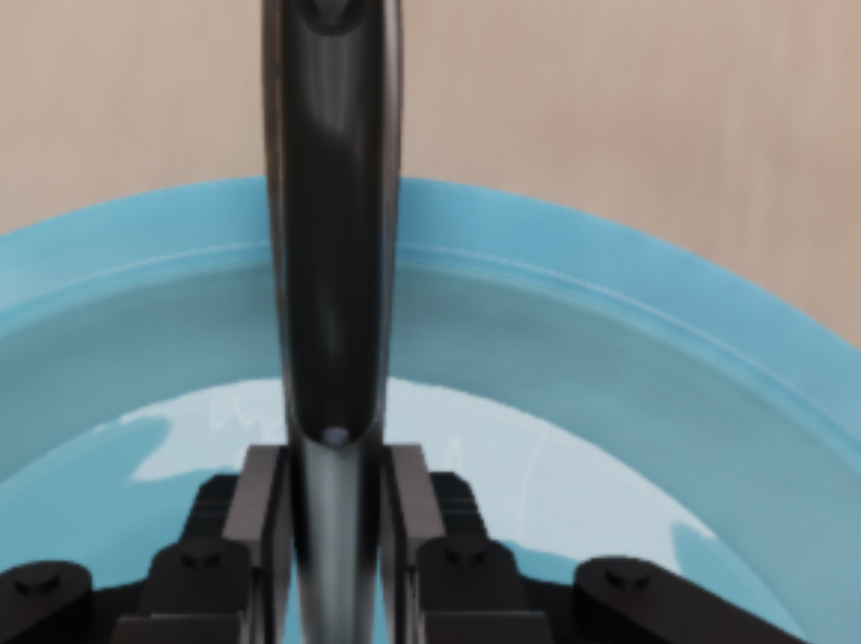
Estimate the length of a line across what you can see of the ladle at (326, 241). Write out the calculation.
Physical size ≈ 1.9 cm
Endpoints: (270, 241), (397, 241)
Apparent size = 397 - 270 = 127 px
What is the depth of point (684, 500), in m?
0.189
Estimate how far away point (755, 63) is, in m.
0.270
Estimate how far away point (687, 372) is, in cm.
16.0
